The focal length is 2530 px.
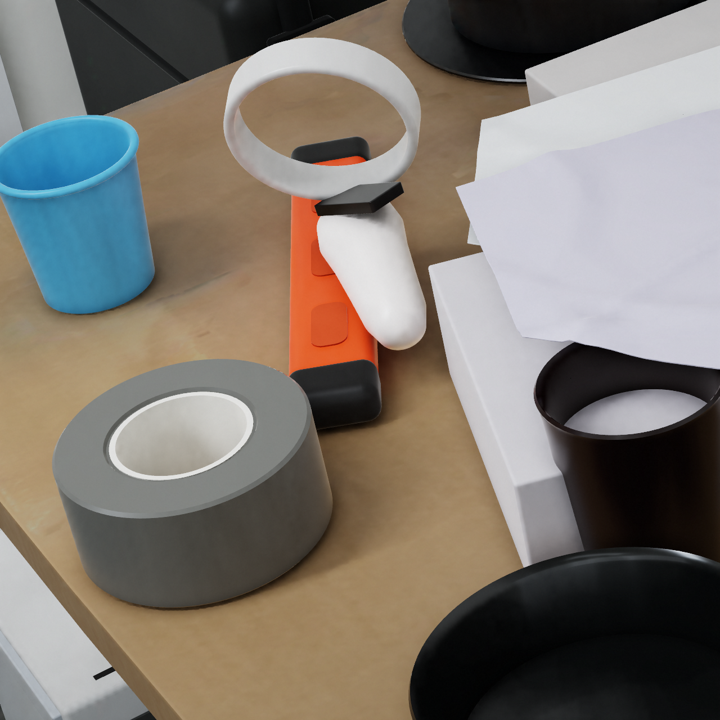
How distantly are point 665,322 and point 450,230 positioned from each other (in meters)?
0.285

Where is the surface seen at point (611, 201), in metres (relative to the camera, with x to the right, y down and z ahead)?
(0.108, -0.068, 1.089)

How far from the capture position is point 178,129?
4.633 feet

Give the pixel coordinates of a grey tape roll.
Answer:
(170, 478)

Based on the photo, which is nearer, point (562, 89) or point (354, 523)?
point (354, 523)

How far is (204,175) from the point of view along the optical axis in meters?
1.362

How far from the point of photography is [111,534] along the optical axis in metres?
1.039

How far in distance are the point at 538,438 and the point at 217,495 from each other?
0.133 metres

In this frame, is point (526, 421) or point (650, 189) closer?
point (526, 421)

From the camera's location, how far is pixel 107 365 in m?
1.222

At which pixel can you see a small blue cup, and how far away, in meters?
[96,254], 1.243 meters

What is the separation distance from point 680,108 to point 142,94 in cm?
103.7

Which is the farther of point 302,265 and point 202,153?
point 202,153

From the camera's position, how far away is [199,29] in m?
1.926

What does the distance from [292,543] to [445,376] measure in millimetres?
142

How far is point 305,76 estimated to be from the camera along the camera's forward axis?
1437 millimetres

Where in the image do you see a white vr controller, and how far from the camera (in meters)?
(355, 198), 1.187 meters

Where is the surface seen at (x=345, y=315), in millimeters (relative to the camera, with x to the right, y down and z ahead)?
(-7, -21, 1178)

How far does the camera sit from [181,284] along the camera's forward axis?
1.272 meters

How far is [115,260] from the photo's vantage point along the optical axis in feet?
4.099
